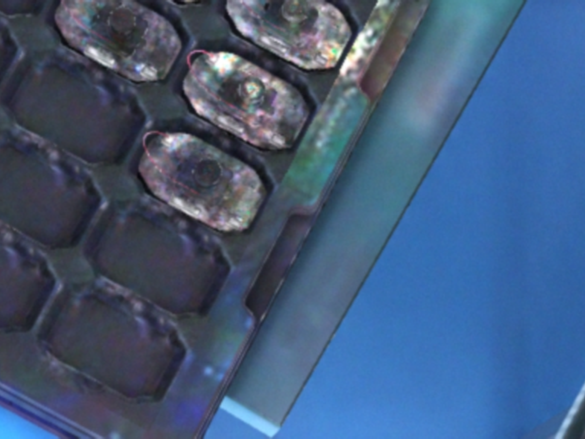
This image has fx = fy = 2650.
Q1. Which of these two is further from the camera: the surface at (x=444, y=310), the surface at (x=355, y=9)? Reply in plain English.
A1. Looking at the surface at (x=444, y=310) and the surface at (x=355, y=9), the one further back is the surface at (x=444, y=310).

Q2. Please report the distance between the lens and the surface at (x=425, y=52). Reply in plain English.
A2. The picture puts the surface at (x=425, y=52) at a depth of 1.48 m.

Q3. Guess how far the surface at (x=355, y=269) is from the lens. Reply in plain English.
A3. The surface at (x=355, y=269) appears at a camera distance of 1.45 m.

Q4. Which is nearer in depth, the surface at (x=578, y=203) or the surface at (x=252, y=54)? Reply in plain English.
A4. Out of the surface at (x=578, y=203) and the surface at (x=252, y=54), closest to the camera is the surface at (x=252, y=54).

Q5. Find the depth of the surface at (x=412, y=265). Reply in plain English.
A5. In camera coordinates, the surface at (x=412, y=265) has a depth of 2.23 m.

